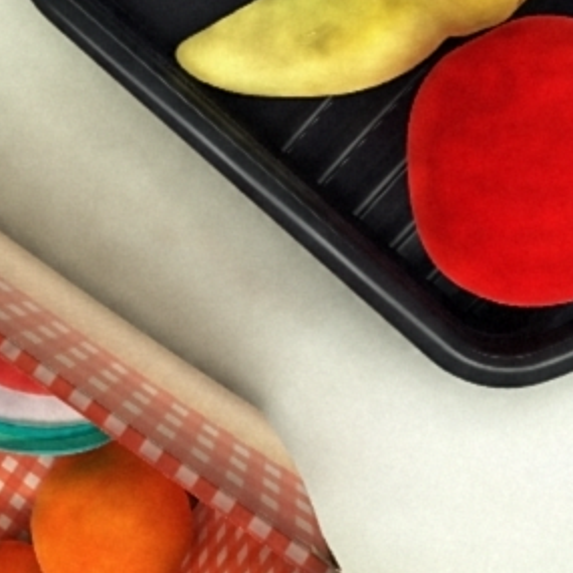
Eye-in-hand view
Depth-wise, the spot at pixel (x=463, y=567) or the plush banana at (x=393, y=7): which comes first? The plush banana at (x=393, y=7)
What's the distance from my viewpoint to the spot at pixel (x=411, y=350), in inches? Approx. 10.8 inches
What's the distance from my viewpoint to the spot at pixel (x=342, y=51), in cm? Approx. 20.9 centimetres
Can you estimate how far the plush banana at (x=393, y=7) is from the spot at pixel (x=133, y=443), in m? Approx. 0.136 metres
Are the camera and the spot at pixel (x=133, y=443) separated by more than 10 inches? No
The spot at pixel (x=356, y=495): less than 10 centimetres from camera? No
